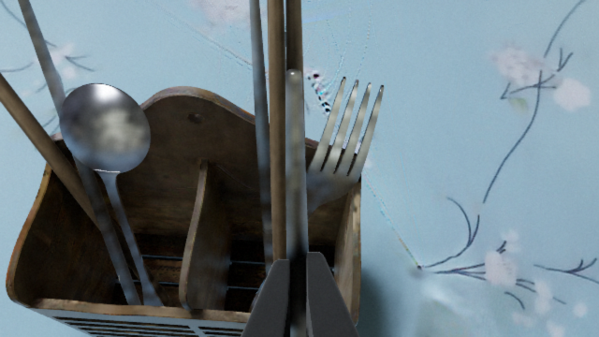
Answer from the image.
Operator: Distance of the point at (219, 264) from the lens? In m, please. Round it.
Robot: Looks like 0.31 m.
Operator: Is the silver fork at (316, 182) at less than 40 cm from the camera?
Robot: yes
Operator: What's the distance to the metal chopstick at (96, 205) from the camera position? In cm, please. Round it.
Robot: About 25 cm from the camera.
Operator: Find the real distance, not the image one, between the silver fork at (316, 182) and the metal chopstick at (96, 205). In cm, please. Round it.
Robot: approx 10 cm
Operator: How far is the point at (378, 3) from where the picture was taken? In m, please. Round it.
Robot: Depth: 0.46 m.
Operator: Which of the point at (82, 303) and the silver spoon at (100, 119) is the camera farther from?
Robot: The point at (82, 303) is farther.
